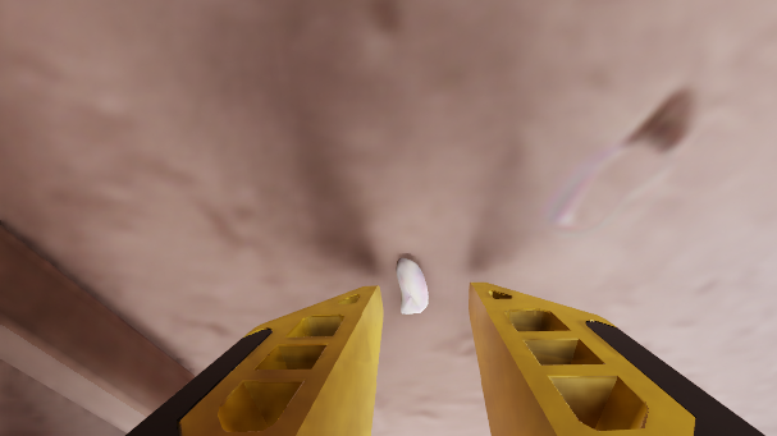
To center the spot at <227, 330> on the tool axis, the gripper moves 8.4 centimetres to the left and 3.2 centimetres down.
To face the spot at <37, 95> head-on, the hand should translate 11.0 centimetres to the left and 6.3 centimetres up.
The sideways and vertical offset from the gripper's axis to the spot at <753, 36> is 7.5 centimetres to the right and 7.6 centimetres up.
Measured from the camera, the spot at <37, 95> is 7.9 centimetres away.
